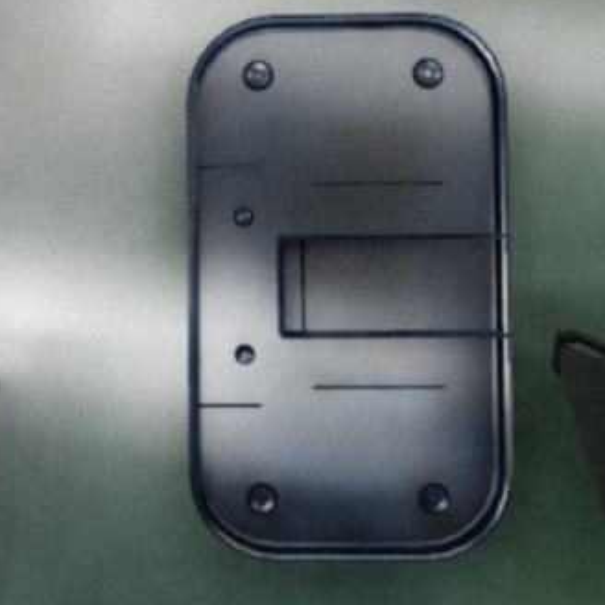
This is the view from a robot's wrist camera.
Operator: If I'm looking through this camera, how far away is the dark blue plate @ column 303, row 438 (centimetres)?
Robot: 12.2 cm
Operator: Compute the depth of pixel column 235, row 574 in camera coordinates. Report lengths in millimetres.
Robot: 125 mm
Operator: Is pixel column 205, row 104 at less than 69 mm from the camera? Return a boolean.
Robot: false
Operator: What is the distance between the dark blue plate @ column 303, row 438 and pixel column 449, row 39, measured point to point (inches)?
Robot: 2.2 in
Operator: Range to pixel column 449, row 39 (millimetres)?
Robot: 121 mm
